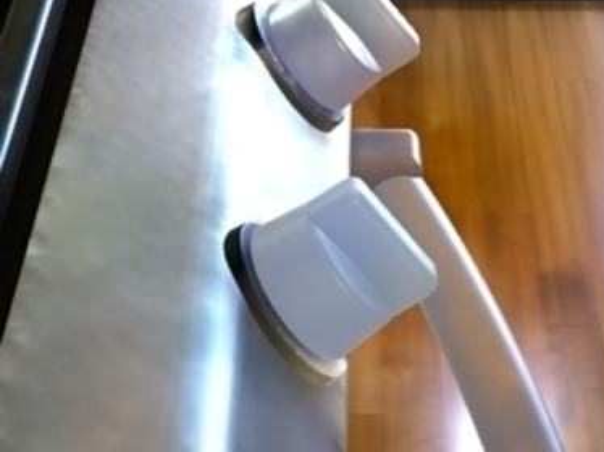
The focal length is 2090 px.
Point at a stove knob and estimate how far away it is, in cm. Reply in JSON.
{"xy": [375, 268], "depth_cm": 56.6}
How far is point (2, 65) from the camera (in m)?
0.632
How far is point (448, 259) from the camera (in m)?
0.727
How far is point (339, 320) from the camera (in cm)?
55.6
